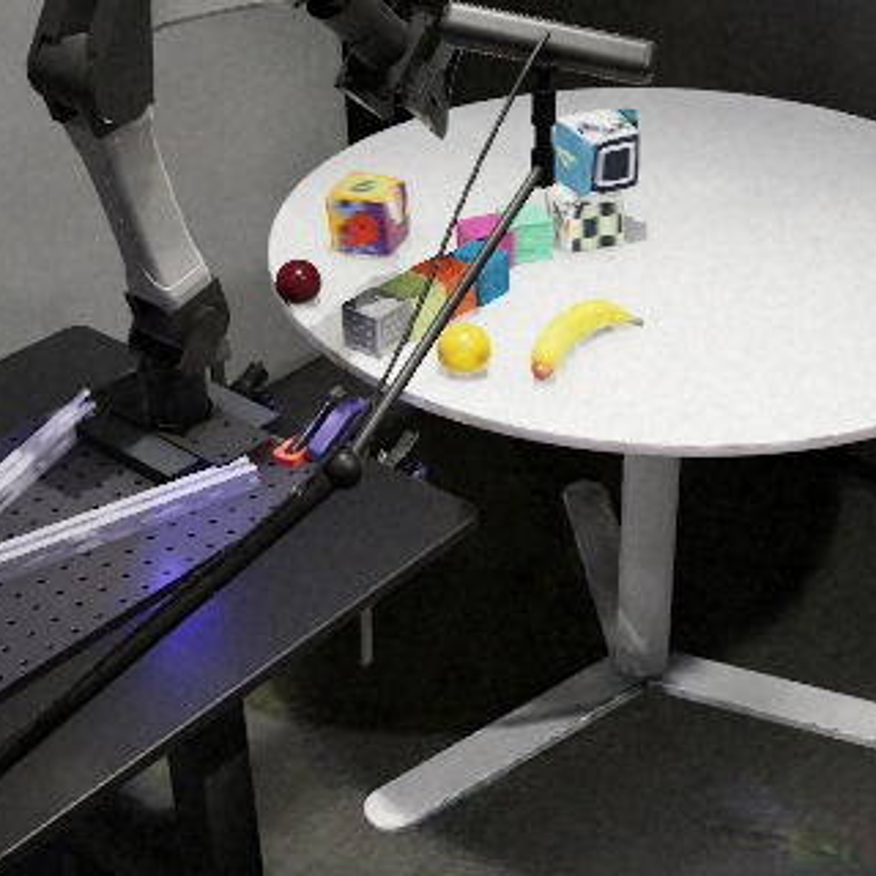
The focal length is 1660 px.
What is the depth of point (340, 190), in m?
2.007
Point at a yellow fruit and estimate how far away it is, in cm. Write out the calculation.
Pixel: (455, 354)
Opposite edges: (464, 323), (464, 375)
Size in pixels = 375 - 323 = 52 px
Actual size: about 5.6 cm
Distance from the camera = focal length * actual size / size in pixels = 1660 * 5.6 / 52 = 178.8 cm
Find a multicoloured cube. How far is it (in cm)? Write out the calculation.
Pixel: (354, 217)
Opposite edges: (328, 213), (409, 213)
Size in pixels = 409 - 328 = 81 px
Actual size: about 10.1 cm
Distance from the camera = focal length * actual size / size in pixels = 1660 * 10.1 / 81 = 207.0 cm
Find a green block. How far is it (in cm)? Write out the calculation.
Pixel: (537, 234)
Opposite edges: (532, 202), (532, 262)
Size in pixels = 262 - 202 = 60 px
Actual size: about 7.5 cm
Distance from the camera = focal length * actual size / size in pixels = 1660 * 7.5 / 60 = 207.5 cm
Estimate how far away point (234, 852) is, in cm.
188.3
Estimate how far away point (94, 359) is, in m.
1.782
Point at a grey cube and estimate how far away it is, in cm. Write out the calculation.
Pixel: (376, 329)
Opposite edges: (362, 353), (383, 290)
Size in pixels = sqrt((383 - 362)^2 + (353 - 290)^2) = 66 px
Actual size: about 7.4 cm
Distance from the camera = focal length * actual size / size in pixels = 1660 * 7.4 / 66 = 186.1 cm
